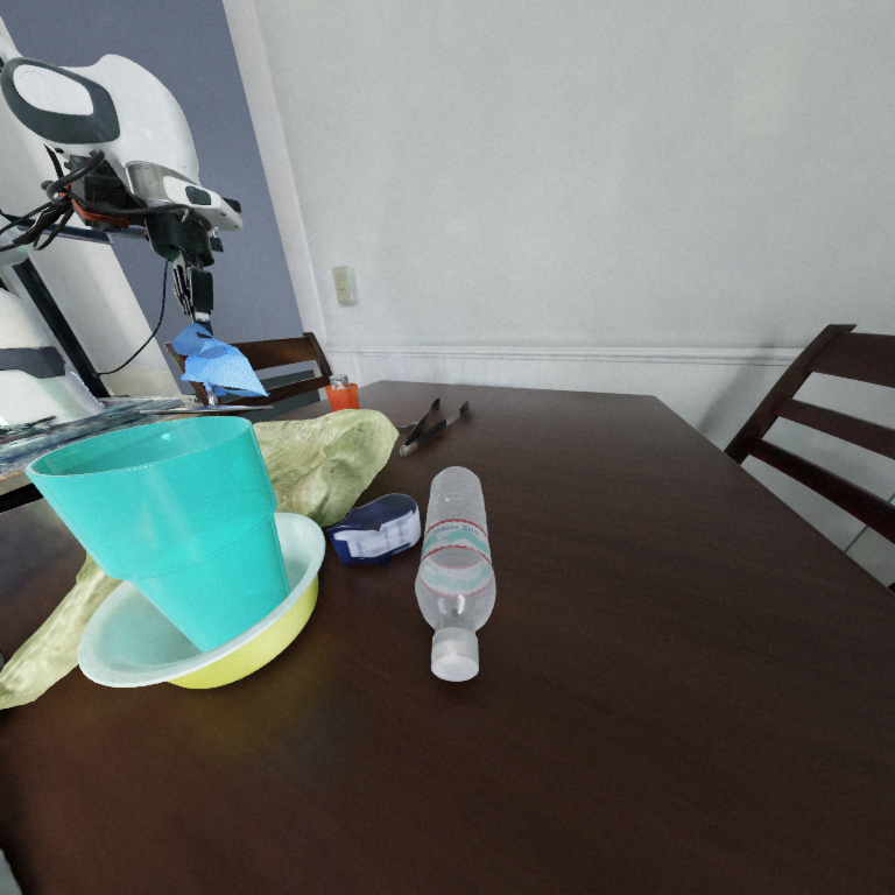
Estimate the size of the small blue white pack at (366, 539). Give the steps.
Real span ≈ 8.6 cm
Opposite edges: (338, 554), (418, 513)
Apparent span = √((418 − 338)² + (554 − 513)²) = 90 px
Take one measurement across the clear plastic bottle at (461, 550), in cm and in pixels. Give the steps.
Real span ≈ 5.8 cm
Opposite edges: (421, 550), (490, 550)
Apparent span = 490 − 421 = 69 px
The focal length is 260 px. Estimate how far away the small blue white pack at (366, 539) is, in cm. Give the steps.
Distance = focal length × real span ÷ apparent span = 260 × 8.6 ÷ 90 = 24.8 cm
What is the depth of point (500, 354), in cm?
90.4
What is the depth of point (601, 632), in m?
0.20
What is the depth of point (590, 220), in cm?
68.7
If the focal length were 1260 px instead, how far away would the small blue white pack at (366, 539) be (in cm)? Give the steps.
Distance = focal length × real span ÷ apparent span = 1260 × 8.6 ÷ 90 = 120.4 cm
